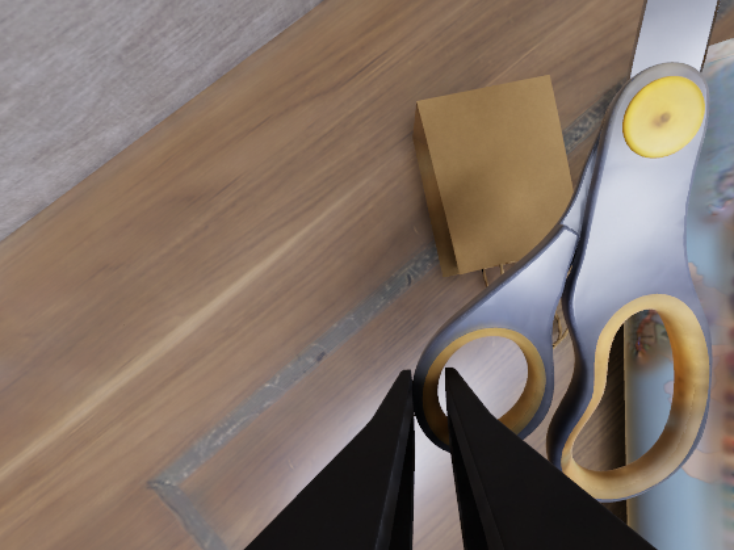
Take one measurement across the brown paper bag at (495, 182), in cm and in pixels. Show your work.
Physical span ≈ 14.6 cm
Edges: (477, 89), (512, 262)
Apparent span = √((512 − 477)² + (262 − 89)²) = 177 px
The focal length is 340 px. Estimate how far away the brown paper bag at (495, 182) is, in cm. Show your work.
Depth = focal length × physical span / apparent span = 340 × 14.6 / 177 = 28.0 cm
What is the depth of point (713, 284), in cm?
23.4
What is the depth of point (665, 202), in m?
0.079
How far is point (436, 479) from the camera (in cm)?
32.7
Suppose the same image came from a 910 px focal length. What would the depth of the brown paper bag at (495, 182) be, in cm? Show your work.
Depth = focal length × physical span / apparent span = 910 × 14.6 / 177 = 75.1 cm
